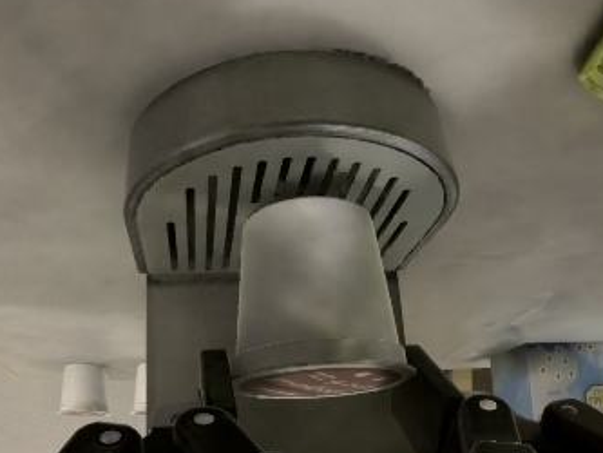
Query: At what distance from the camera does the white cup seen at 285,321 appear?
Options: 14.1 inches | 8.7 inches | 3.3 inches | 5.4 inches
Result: 5.4 inches
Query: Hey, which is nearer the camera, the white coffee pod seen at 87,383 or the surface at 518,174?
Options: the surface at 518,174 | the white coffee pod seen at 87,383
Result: the surface at 518,174
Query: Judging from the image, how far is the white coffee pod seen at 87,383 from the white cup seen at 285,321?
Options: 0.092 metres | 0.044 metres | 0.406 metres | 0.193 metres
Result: 0.406 metres
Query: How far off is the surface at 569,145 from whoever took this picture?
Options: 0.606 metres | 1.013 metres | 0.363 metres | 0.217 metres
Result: 0.217 metres
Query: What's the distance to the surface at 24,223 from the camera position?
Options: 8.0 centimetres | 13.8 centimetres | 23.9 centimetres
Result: 23.9 centimetres
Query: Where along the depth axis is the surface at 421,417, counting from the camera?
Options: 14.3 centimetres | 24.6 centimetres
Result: 14.3 centimetres
